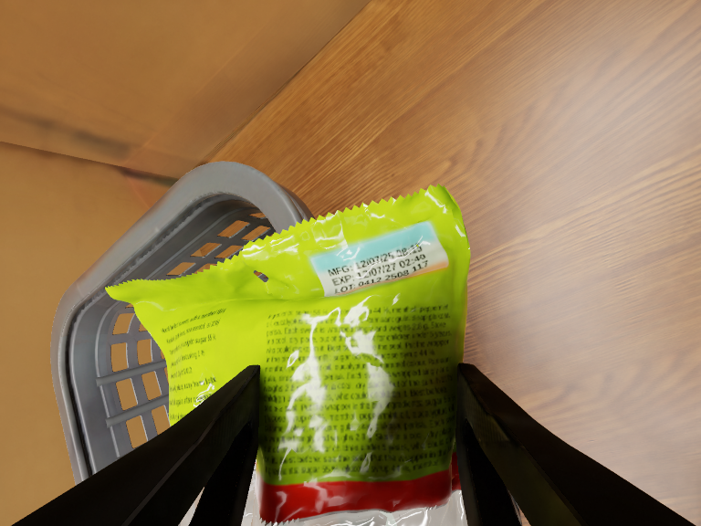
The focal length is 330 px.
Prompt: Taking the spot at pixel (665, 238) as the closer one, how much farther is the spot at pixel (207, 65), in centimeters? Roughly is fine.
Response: 12 cm

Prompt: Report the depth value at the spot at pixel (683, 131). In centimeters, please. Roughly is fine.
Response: 30 cm

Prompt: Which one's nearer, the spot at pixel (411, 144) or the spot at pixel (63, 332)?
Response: the spot at pixel (63, 332)

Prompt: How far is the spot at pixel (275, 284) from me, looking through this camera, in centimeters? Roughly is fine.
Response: 11 cm

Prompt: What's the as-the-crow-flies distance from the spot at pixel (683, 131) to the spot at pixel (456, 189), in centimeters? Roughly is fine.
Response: 20 cm

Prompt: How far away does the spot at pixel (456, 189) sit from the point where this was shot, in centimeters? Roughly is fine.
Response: 40 cm

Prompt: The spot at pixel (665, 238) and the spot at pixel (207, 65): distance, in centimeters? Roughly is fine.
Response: 55 cm

